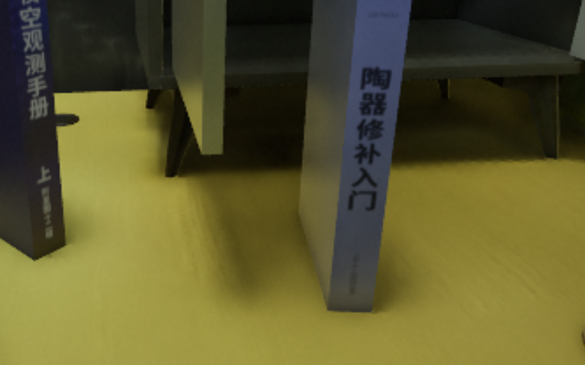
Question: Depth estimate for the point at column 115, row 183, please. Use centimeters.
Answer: 66.4 cm

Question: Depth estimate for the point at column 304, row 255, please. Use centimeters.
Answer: 56.8 cm

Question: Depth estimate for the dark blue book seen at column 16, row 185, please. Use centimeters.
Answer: 48.3 cm

